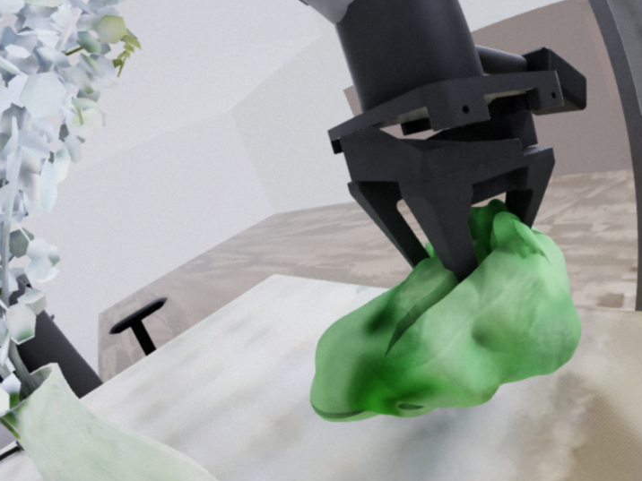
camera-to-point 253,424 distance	232 millimetres.
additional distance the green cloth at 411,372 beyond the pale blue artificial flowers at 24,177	33 millimetres.
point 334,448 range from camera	185 millimetres.
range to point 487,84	85 millimetres.
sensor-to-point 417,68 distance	107 millimetres.
